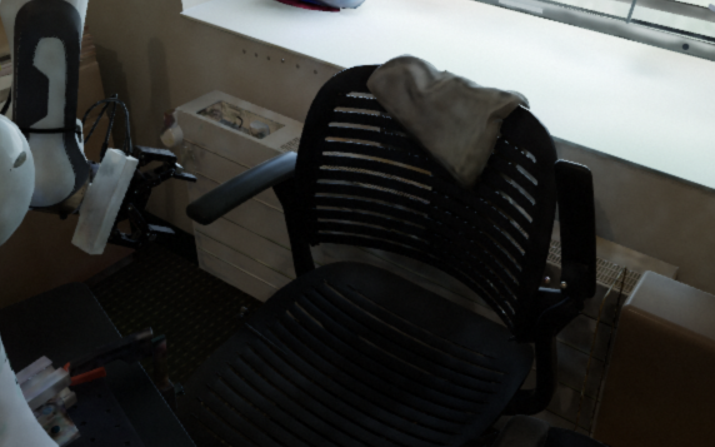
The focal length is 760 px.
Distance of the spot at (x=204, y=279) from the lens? 213 cm
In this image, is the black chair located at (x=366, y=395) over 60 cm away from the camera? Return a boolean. True
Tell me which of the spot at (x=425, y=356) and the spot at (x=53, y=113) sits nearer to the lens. The spot at (x=53, y=113)
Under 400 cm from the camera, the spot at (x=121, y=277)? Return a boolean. True
